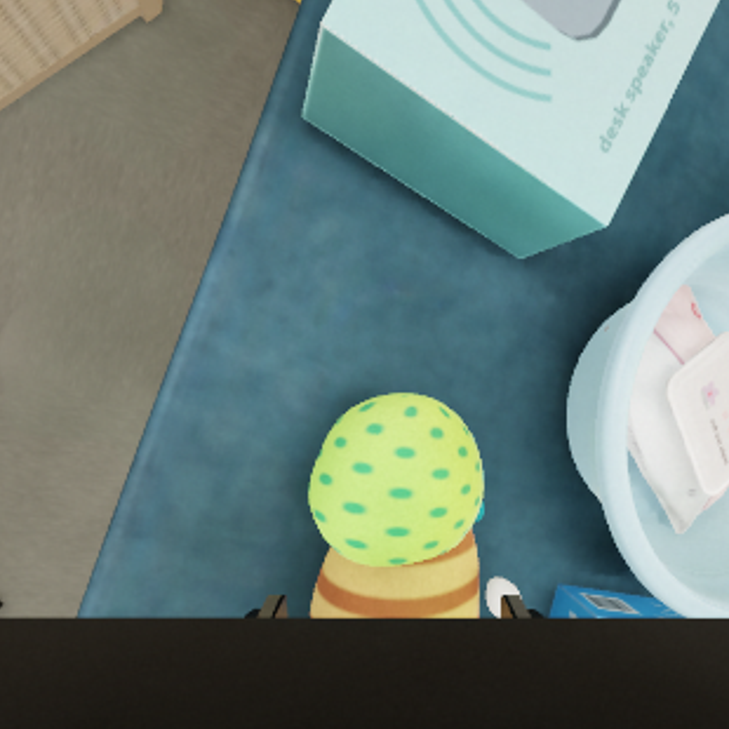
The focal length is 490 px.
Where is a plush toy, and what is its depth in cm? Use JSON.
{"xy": [363, 480], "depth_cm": 23.7}
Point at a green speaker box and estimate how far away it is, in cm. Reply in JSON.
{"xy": [466, 17], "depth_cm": 21.8}
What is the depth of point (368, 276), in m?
0.308
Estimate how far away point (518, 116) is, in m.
0.228
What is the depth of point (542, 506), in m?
0.357
